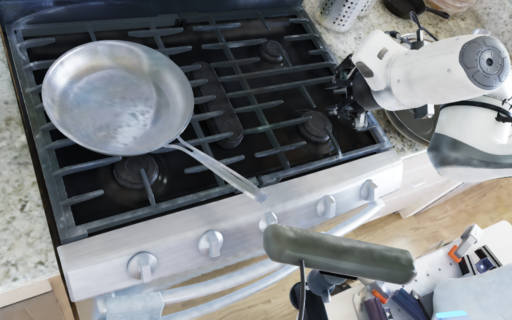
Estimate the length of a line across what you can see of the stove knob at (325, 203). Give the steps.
Physical size ≈ 4.9 cm
Edges: (325, 217), (326, 195)
Apparent size = sqrt((326 - 325)^2 + (217 - 195)^2) = 22 px
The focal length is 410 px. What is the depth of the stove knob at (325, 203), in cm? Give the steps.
Distance from the camera = focal length * physical size / apparent size = 410 * 4.9 / 22 = 91.3 cm
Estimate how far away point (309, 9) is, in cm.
121.5
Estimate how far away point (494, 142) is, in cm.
55.1
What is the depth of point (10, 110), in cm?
76.9
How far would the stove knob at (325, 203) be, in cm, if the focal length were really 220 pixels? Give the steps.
Distance from the camera = focal length * physical size / apparent size = 220 * 4.9 / 22 = 49.0 cm
